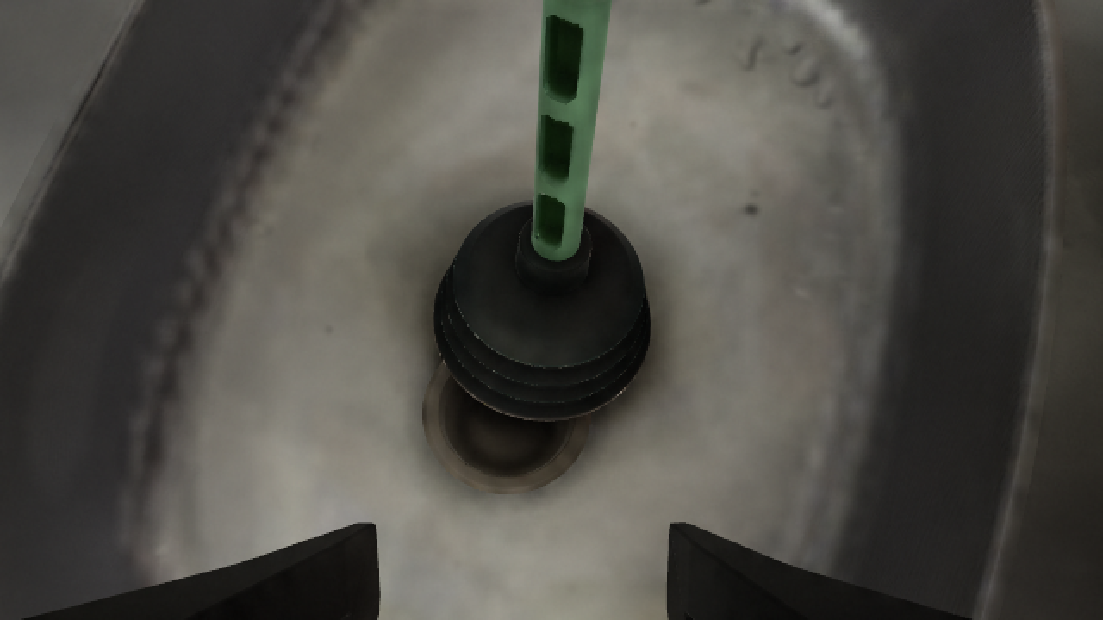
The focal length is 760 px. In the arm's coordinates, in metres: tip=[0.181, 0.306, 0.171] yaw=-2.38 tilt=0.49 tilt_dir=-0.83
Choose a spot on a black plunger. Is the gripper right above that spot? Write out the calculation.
Black plunger: at (550, 281)
Spot straight below the gripper: (534, 528)
Error right in the image: about 0.006 m
Error up in the image: about 0.089 m
Image right, in the arm's axes = (cos(yaw), sin(yaw)) = (cos(-2.38), sin(-2.38)) = (-0.724, -0.690)
Image up, in the arm's axes = (-sin(yaw), cos(yaw)) = (0.690, -0.724)
Move = error right * image right + error up * image up = 0.006 * (-0.724, -0.690) + 0.089 * (0.690, -0.724) = (0.057, -0.069) m
Target = tip + move = (0.181, 0.306) + (0.057, -0.069) = (0.238, 0.237) m
Distance to move = sqrt(0.057^2 + (-0.069)^2) = 0.089 m
Lined up (within 0.02 m)? 0.089 >= 0.02, so no
